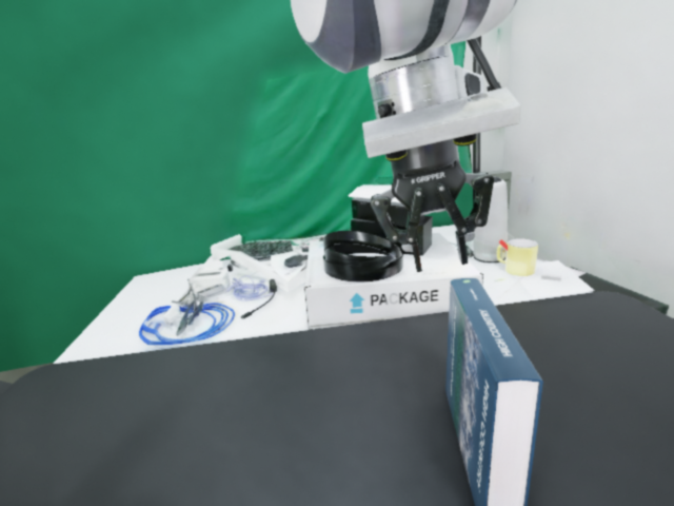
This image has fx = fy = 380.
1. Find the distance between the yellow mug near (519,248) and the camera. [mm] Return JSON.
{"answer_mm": 1085}
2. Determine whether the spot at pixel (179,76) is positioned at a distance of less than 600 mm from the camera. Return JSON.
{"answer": false}
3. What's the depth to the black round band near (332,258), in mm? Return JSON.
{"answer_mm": 921}
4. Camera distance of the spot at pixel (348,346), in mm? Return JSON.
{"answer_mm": 805}
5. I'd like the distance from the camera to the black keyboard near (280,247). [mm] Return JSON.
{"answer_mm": 1381}
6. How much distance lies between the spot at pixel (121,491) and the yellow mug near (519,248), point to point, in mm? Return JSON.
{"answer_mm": 1050}
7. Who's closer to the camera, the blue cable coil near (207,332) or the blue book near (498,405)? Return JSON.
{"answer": "blue book"}
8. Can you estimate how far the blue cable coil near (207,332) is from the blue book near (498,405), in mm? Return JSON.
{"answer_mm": 725}
